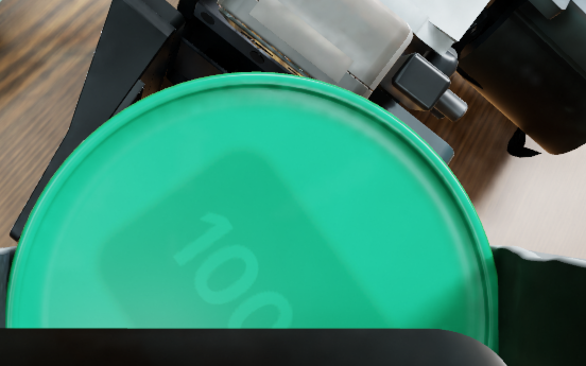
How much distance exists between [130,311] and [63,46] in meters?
0.210

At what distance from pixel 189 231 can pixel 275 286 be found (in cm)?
1.4

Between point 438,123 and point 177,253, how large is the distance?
24.8 centimetres

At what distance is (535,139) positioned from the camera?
307mm

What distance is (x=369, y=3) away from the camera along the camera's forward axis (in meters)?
0.168

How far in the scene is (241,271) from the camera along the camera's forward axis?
0.100m

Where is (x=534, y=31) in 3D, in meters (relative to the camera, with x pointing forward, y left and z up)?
(0.275, -0.089, 0.056)

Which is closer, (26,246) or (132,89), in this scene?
(26,246)

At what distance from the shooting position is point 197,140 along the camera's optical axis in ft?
0.336

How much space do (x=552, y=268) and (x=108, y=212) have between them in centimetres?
5.7

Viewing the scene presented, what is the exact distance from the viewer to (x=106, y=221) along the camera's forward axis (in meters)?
0.101

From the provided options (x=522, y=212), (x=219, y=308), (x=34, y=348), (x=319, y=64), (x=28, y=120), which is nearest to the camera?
(x=34, y=348)

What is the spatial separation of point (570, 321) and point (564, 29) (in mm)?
218

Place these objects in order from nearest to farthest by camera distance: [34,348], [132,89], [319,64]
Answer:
[34,348] → [319,64] → [132,89]

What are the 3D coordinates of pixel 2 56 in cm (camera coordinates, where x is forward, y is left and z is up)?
(27.7, 10.8, 4.7)

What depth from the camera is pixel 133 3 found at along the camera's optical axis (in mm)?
221

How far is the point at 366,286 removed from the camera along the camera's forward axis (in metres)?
0.100

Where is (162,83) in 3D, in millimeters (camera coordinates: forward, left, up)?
(275, 48, 37)

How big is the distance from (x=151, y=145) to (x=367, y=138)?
30mm

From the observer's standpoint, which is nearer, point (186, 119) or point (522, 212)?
point (186, 119)

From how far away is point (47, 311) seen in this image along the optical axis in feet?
0.327

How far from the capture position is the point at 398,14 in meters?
0.178

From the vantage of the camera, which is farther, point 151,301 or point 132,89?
point 132,89
